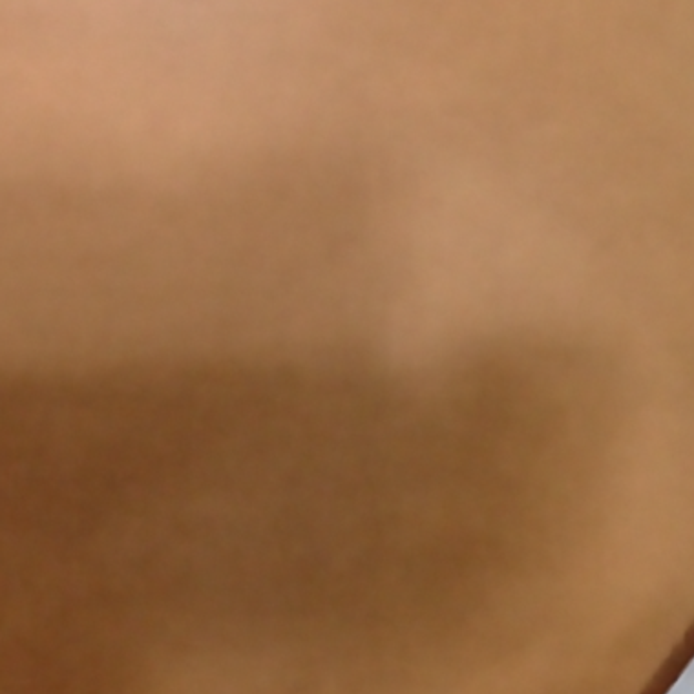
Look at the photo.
> Estimate, in the real 3D scene, the distance from the spot at pixel <168, 72> to the spot at pixel <428, 362>.
0.058m
> I'm checking: the spot at pixel <468, 660> further than 0.4m from the camera? Write 1 for yes and 0 for no.
0
> Could you estimate how far the spot at pixel <368, 572> is from the camera?
0.216m
> Distance from the spot at pixel <368, 572> to the spot at pixel <415, 658>?
0.021m
